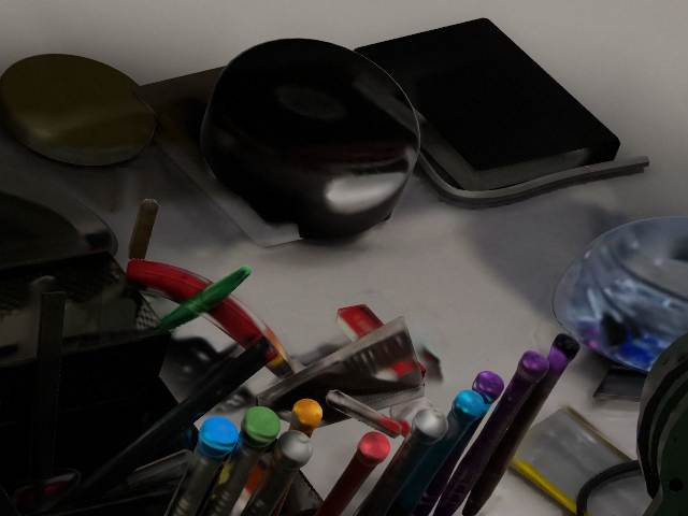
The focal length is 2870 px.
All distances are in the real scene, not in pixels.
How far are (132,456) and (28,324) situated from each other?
0.09 metres

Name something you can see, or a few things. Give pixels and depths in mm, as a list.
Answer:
- red screwdriver [349,481]: 1030 mm
- blue-capped screwdriver [194,489]: 1011 mm
- grey cord [603,170]: 1428 mm
- olive-yellow disc [72,104]: 1335 mm
- glossy black disc [270,124]: 1318 mm
- purple screwdriver [509,407]: 1129 mm

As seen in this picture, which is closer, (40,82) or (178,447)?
(178,447)

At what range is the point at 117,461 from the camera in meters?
1.06

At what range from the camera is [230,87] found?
1.32 meters

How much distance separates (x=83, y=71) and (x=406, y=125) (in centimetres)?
15.6

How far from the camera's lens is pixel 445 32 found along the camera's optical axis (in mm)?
1469

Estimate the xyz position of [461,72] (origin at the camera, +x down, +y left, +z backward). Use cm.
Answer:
(-9.3, -5.9, -144.4)

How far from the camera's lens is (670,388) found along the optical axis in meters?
0.79

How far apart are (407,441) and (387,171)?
27.6 cm

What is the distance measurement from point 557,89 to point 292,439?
49.9cm

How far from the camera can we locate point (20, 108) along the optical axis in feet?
4.34

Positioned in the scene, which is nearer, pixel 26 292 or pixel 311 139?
pixel 26 292

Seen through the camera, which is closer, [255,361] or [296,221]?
[255,361]

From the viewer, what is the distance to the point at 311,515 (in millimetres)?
1114

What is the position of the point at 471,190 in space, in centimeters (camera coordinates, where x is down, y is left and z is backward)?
(-3.2, -6.1, -138.5)

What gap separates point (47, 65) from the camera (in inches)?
53.34

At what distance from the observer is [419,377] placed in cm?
112.9
